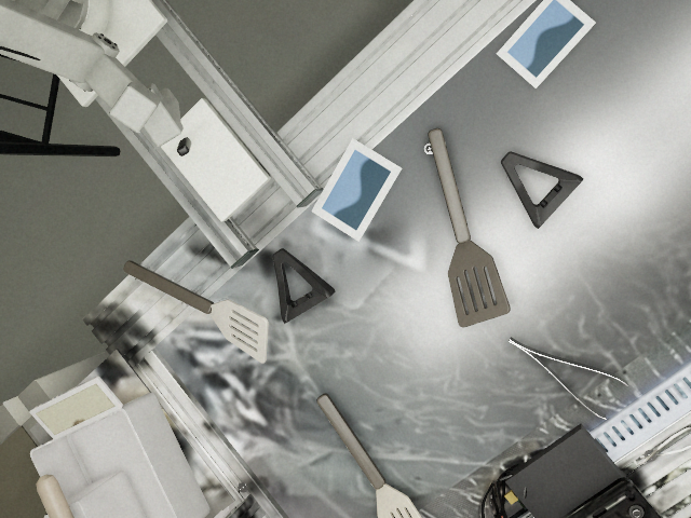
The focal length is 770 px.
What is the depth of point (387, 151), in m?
0.85
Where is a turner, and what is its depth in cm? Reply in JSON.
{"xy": [224, 324], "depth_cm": 91.4}
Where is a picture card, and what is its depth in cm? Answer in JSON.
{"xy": [349, 204], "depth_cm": 86.4}
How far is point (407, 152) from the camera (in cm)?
84.3
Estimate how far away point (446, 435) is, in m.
0.87
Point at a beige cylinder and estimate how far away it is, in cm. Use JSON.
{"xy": [45, 487], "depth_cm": 87.5}
